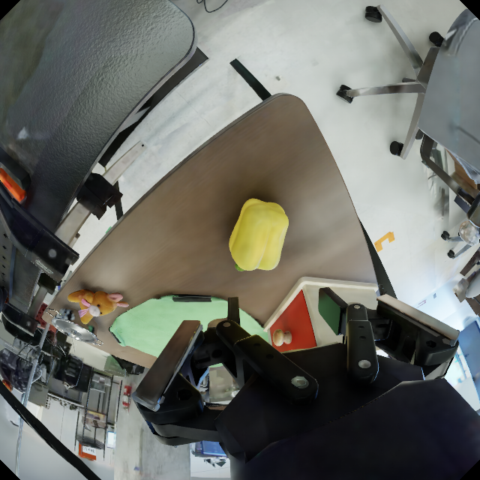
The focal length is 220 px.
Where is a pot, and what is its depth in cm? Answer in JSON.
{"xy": [91, 327], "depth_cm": 32.5}
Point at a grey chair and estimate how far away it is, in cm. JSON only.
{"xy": [448, 103], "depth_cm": 28.0}
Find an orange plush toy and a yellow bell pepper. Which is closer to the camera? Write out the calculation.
Orange plush toy: at (106, 304), depth ≈ 26.9 cm
Yellow bell pepper: at (249, 246), depth ≈ 18.0 cm
Comparison: 18.0 < 26.9
Answer: yellow bell pepper
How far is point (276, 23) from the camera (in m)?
0.515
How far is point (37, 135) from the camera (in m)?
0.099
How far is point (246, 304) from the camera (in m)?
0.313
